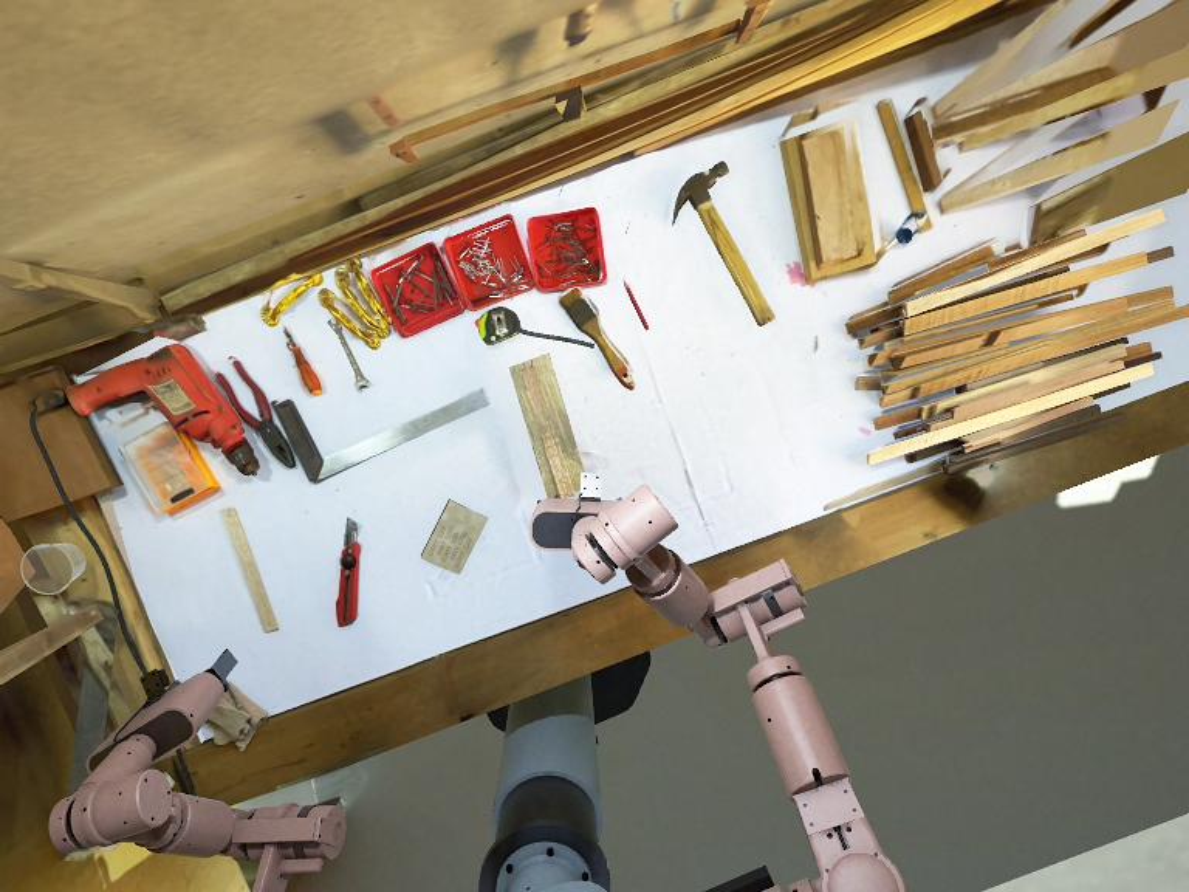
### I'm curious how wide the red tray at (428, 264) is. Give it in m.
The red tray at (428, 264): about 0.11 m.

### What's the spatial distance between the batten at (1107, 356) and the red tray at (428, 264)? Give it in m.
The distance is about 1.08 m.

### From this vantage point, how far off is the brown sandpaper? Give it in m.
About 1.31 m.

